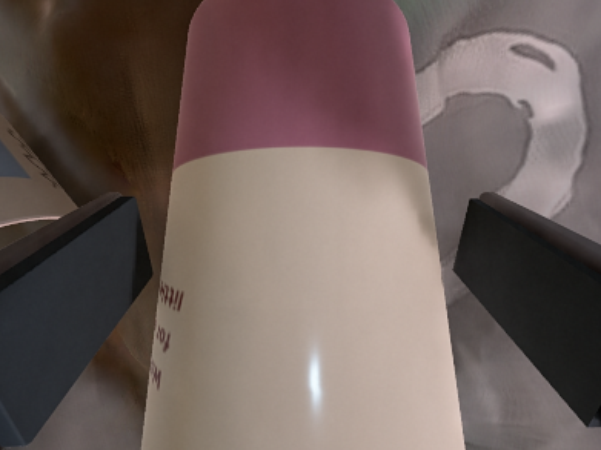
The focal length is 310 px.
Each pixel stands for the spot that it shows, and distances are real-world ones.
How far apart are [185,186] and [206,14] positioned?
0.038 metres

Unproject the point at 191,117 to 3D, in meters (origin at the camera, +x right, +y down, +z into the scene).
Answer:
(-0.023, -0.023, 0.068)

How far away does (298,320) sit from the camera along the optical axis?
0.170ft

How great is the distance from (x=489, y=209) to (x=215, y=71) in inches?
2.54

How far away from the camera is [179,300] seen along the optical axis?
61 mm

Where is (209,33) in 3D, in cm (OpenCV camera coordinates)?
(-1.9, -4.1, 6.7)

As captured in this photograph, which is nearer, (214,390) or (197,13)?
(214,390)

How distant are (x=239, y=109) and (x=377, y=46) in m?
0.031

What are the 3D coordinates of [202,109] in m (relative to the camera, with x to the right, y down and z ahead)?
(-0.020, -0.024, 0.065)

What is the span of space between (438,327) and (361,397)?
2.3cm

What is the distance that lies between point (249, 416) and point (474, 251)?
5.9 cm

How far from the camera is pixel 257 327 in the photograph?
52mm

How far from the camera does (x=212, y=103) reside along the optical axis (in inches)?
2.49

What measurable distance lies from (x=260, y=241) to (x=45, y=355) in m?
0.035

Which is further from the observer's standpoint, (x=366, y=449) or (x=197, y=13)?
(x=197, y=13)

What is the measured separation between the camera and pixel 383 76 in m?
0.064

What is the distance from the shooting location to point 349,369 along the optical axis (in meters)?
0.051

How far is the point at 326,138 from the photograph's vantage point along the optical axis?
0.057 meters

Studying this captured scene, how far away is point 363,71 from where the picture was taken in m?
0.062

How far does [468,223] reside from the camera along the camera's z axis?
7.5 centimetres
